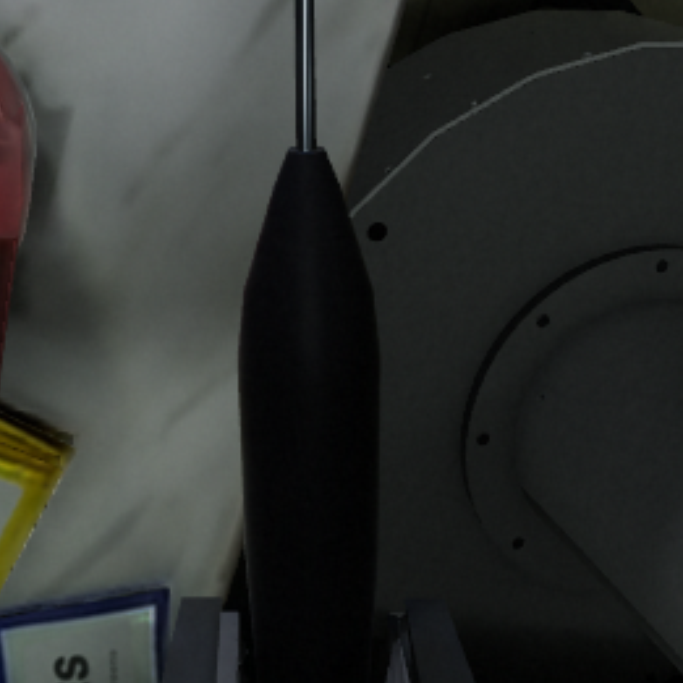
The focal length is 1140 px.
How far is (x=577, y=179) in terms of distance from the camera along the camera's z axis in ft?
2.362

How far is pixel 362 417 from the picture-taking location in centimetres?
11.3

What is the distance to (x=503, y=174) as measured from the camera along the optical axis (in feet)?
2.307

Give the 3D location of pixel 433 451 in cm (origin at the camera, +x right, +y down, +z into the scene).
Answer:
(5.9, 6.8, 77.1)

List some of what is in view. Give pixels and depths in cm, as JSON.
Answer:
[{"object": "black screwdriver", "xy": [315, 299], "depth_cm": 10.7}]

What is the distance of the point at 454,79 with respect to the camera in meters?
0.729

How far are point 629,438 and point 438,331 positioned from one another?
0.132 m

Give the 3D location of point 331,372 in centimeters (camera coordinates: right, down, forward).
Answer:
(-0.1, 0.3, 11.0)

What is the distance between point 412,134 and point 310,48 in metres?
0.601

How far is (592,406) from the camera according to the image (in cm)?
70.8

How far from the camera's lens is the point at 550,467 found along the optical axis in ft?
2.404

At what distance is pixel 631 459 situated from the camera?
668 millimetres

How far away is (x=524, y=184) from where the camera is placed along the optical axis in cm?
71.1
